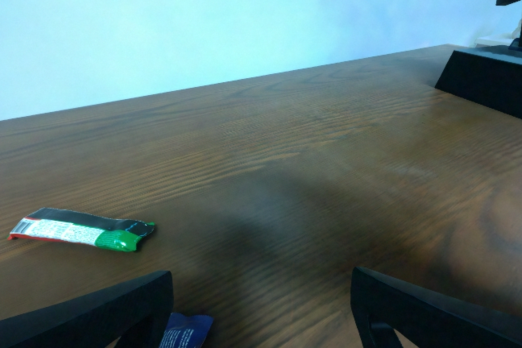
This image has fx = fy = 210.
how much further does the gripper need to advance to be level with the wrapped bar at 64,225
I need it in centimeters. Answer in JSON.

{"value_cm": 12}

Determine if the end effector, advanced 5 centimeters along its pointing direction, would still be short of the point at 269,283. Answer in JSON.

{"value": true}

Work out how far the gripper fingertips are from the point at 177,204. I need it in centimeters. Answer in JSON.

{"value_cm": 19}

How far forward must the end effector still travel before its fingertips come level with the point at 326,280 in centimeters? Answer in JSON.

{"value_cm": 10}

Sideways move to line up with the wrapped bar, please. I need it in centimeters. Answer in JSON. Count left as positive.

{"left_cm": 19}

